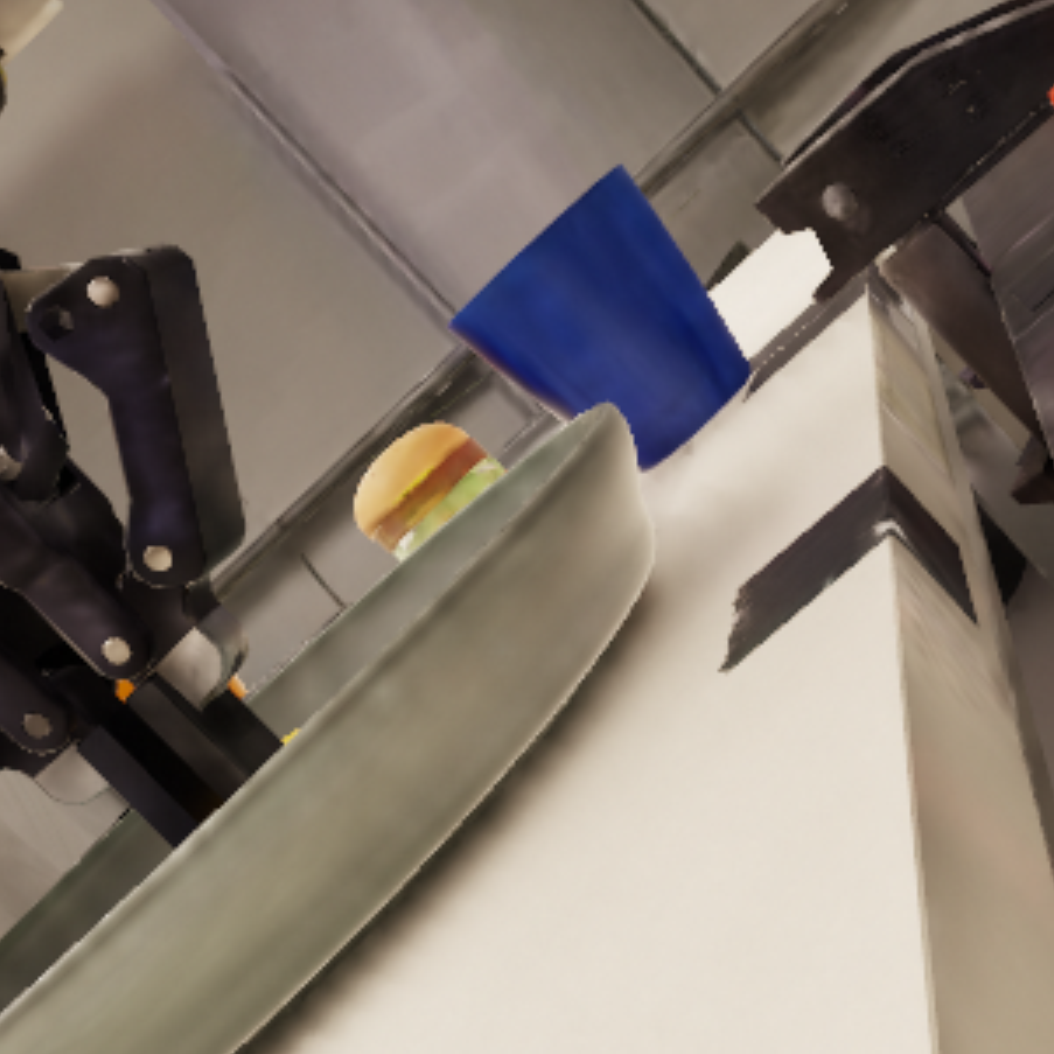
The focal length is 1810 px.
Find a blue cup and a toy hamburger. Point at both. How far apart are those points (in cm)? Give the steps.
Blue cup: pixel (656, 351), depth ≈ 56.9 cm
Toy hamburger: pixel (376, 484), depth ≈ 83.2 cm
Gap across the image ≈ 13.3 cm
Depth gap = 83.2 − 56.9 = 26.3 cm
Total distance = √(gap across the image² + depth gap²) = √(13.3² + 26.3²) = 29.5 cm
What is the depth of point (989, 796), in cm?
20.6
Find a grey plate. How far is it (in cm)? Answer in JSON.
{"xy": [439, 660], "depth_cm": 30.6}
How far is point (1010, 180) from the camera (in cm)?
49.3
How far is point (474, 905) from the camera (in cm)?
28.5
